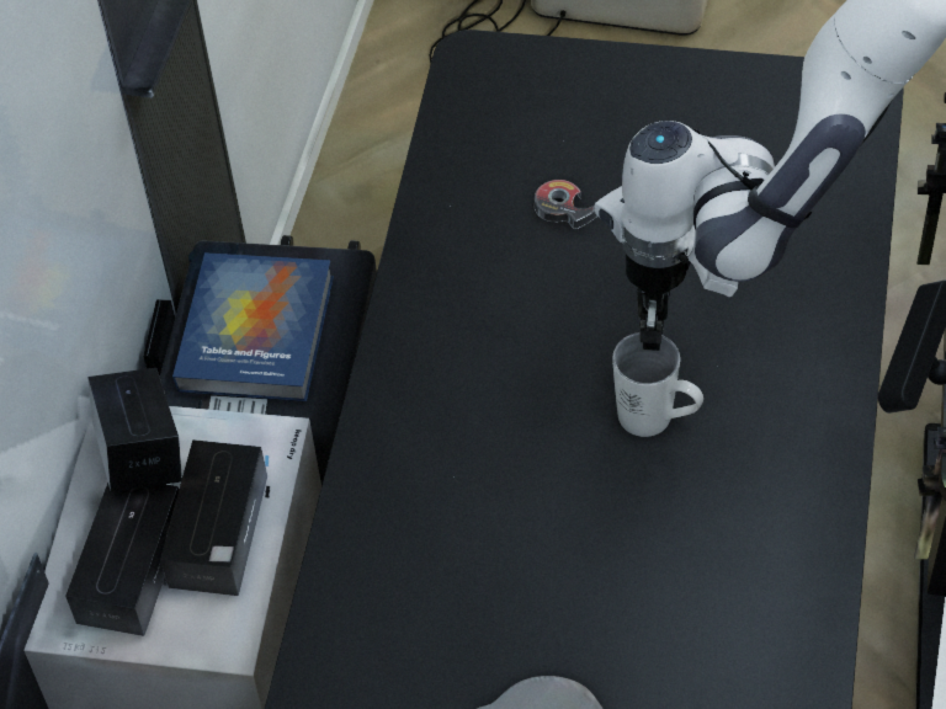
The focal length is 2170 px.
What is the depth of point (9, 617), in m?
2.994
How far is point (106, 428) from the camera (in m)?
3.006
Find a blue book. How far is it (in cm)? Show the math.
Position in the image: (239, 307)
Edge pixels: (187, 321), (321, 331)
Size in the image = √((321 − 187)² + (331 − 321)²) = 134 px
True size ≈ 20.6 cm
Distance from the camera = focal length × true size / size in the image = 2170 × 20.6 / 134 = 333.6 cm
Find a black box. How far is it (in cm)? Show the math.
Position in the image: (205, 521)
Edge pixels: (196, 590), (231, 444)
Size in the image = √((231 − 196)² + (590 − 444)²) = 150 px
True size ≈ 21.3 cm
Distance from the camera = focal length × true size / size in the image = 2170 × 21.3 / 150 = 308.1 cm
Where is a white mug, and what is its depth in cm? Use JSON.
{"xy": [652, 387], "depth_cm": 272.8}
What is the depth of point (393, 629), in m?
2.697
